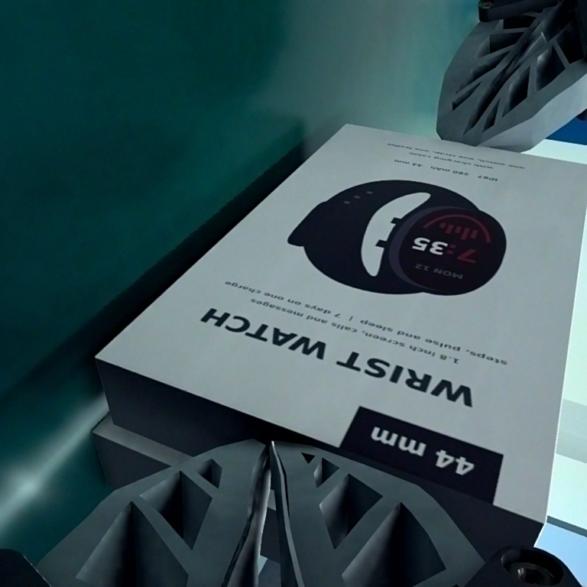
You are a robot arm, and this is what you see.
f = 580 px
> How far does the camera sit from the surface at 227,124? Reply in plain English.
Depth: 18 cm.
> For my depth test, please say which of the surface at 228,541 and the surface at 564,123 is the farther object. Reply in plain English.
The surface at 564,123 lies farther out.
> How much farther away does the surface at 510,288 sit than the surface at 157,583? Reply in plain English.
About 8 cm further away.
